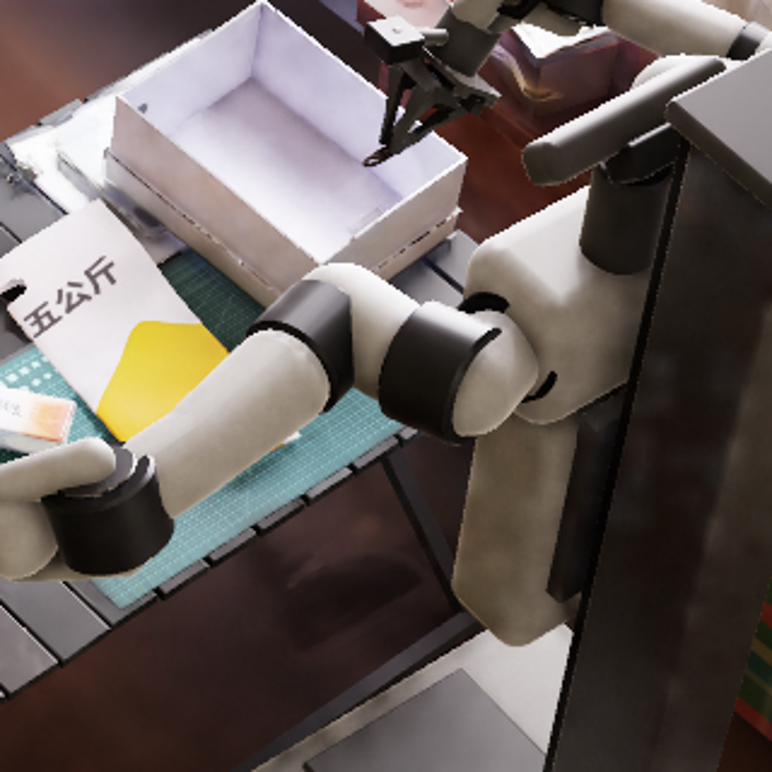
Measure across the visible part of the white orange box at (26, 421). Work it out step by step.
True span ≈ 5.8 cm
Endpoints: (20, 453), (32, 393)
Span in pixels = √((32 - 20)² + (453 - 393)²) = 61 px
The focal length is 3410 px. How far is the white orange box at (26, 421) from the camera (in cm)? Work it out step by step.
Depth = focal length × true span / span in pixels = 3410 × 5.8 / 61 = 324.2 cm
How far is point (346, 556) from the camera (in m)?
3.664
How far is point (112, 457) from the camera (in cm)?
247.1
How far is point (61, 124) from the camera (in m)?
3.410
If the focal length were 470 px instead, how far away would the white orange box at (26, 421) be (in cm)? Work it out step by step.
Depth = focal length × true span / span in pixels = 470 × 5.8 / 61 = 44.7 cm
